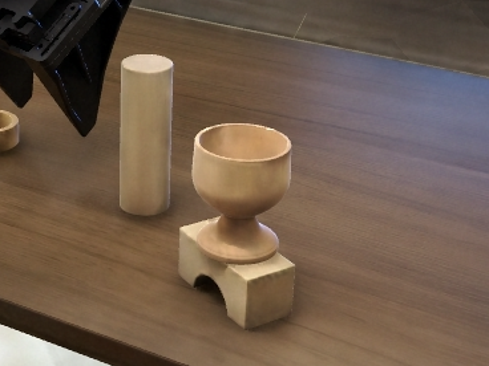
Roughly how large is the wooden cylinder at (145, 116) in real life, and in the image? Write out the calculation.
Real span ≈ 9.4 cm
Endpoints: (144, 215), (147, 54)
Span in pixels = √((147 − 144)² + (215 − 54)²) = 161 px
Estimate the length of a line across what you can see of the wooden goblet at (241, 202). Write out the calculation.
Real span ≈ 7.1 cm
Endpoints: (241, 123), (241, 265)
Span in pixels = 265 − 123 = 142 px
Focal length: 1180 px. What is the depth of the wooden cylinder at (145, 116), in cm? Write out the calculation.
Depth = focal length × real span ÷ span in pixels = 1180 × 9.4 ÷ 161 = 68.9 cm
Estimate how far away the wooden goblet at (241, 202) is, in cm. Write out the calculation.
Depth = focal length × real span ÷ span in pixels = 1180 × 7.1 ÷ 142 = 59.0 cm
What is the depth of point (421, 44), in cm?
93.3
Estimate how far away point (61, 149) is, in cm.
76.9
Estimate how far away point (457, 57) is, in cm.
91.8
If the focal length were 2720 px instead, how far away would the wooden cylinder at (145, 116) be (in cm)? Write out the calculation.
Depth = focal length × real span ÷ span in pixels = 2720 × 9.4 ÷ 161 = 158.8 cm
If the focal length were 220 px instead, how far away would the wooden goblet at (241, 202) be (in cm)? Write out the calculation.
Depth = focal length × real span ÷ span in pixels = 220 × 7.1 ÷ 142 = 11.0 cm
